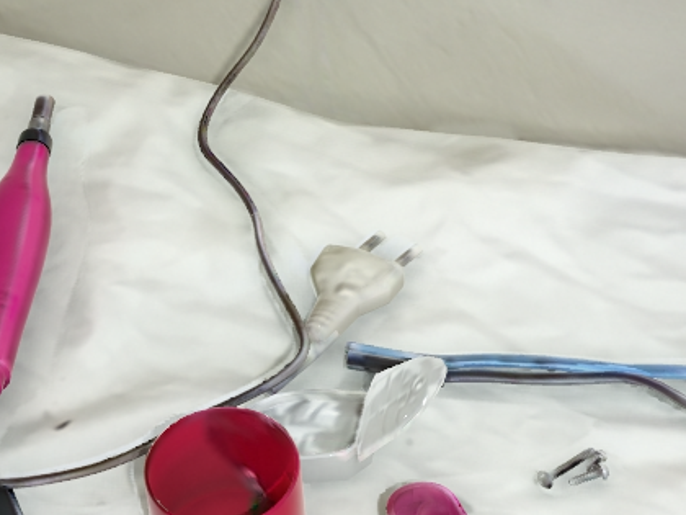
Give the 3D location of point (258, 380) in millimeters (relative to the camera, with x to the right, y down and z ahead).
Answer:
(-32, 47, 911)

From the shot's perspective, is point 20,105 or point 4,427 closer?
point 4,427

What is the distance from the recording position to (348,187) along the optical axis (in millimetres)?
989

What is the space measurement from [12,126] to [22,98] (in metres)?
0.019

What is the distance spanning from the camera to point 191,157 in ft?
3.301

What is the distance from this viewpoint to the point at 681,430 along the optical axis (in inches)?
34.92

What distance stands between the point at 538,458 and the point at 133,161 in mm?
235

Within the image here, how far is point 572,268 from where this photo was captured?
94.6 centimetres

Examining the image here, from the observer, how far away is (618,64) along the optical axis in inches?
38.49

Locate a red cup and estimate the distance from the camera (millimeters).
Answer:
(234, 481), 862 millimeters

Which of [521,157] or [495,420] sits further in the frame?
[521,157]

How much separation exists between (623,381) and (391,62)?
214mm

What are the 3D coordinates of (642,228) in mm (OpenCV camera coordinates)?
(120, -12, 953)

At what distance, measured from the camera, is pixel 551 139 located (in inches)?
40.26

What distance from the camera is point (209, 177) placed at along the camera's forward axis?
3.270 feet

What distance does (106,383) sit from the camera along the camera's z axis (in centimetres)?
91.4

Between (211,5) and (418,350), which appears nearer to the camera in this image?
(418,350)

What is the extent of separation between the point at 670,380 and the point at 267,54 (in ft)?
0.870

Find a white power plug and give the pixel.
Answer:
[348, 283]

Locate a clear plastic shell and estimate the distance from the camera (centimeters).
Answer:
(369, 422), 86.1 centimeters
